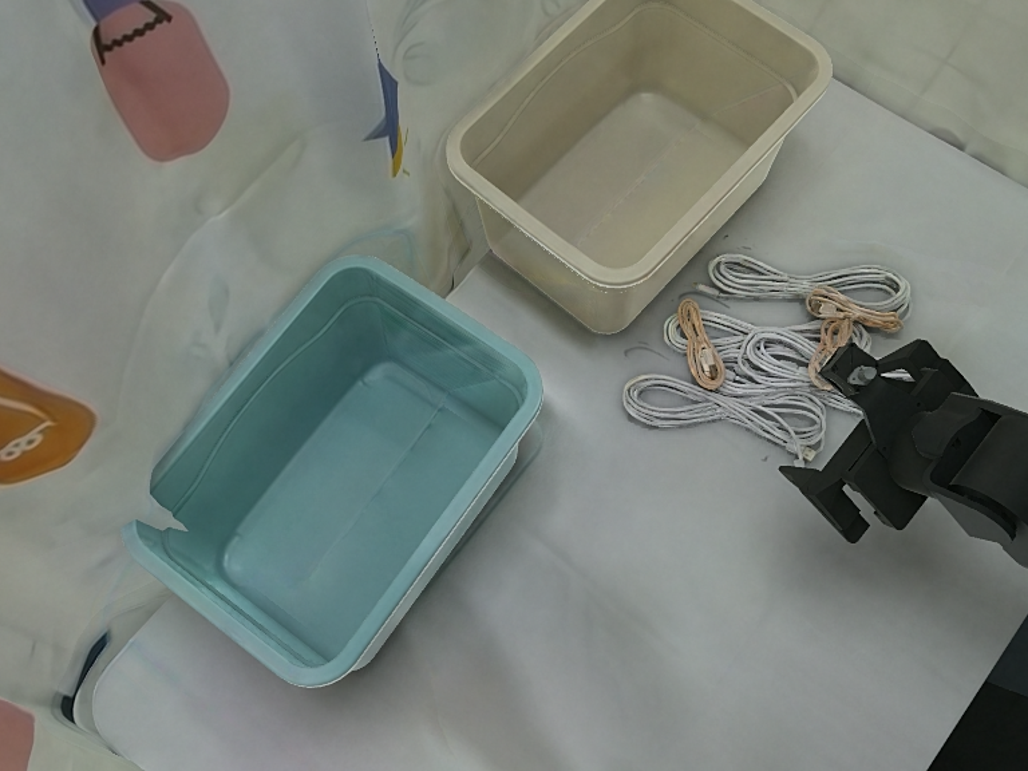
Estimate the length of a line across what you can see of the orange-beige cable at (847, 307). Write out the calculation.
Real size ≈ 8.9 cm
Opposite edges: (805, 297), (900, 320)
Apparent size = √((900 − 805)² + (320 − 297)²) = 98 px
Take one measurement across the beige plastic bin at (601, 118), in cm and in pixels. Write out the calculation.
Real size ≈ 24.3 cm
Opposite edges: (544, 42), (729, 216)
Apparent size = √((729 − 544)² + (216 − 42)²) = 254 px
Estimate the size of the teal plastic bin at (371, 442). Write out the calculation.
Real size ≈ 31.2 cm
Opposite edges: (216, 626), (452, 304)
Apparent size = √((452 − 216)² + (626 − 304)²) = 399 px
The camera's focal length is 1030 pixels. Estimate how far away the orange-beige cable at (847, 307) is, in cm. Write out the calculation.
Distance from the camera = focal length × real size / apparent size = 1030 × 8.9 / 98 = 93.5 cm
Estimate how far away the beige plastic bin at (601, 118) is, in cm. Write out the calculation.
Distance from the camera = focal length × real size / apparent size = 1030 × 24.3 / 254 = 98.5 cm
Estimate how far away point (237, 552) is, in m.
0.949
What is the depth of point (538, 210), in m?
1.063
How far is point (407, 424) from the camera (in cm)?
98.5
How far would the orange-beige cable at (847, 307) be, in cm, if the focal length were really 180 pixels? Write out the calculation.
Distance from the camera = focal length × real size / apparent size = 180 × 8.9 / 98 = 16.3 cm
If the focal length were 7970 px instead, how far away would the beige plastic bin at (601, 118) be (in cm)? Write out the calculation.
Distance from the camera = focal length × real size / apparent size = 7970 × 24.3 / 254 = 762.5 cm
